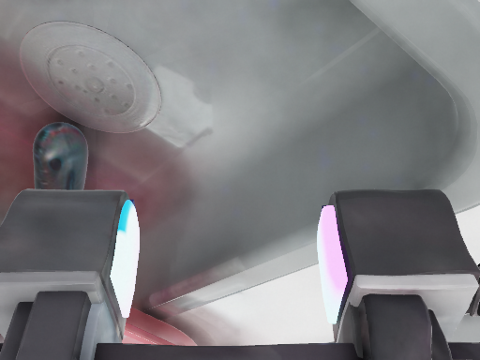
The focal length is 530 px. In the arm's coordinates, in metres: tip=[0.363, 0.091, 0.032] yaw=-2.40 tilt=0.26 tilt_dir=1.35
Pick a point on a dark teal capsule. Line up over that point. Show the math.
Dark teal capsule: pixel (67, 157)
Spot straight below the gripper: (281, 14)
Offset right in the picture ≈ -0.090 m
Offset up in the picture ≈ -0.076 m
Picture right, in the arm's axes = (cos(yaw), sin(yaw)) = (cos(-2.40), sin(-2.40)) = (-0.737, -0.675)
Picture up, in the arm's axes = (-sin(yaw), cos(yaw)) = (0.675, -0.737)
Move = offset right × picture right + offset up × picture up = -0.090 × (-0.737, -0.675) + (-0.076) × (0.675, -0.737) = (0.015, 0.117) m
Target = tip + move = (0.363, 0.091) + (0.015, 0.117) = (0.378, 0.208) m
Distance to move = √(0.015² + 0.117²) = 0.118 m
Lined up before the move (within 0.02 m)? 0.118 ≥ 0.02, so no
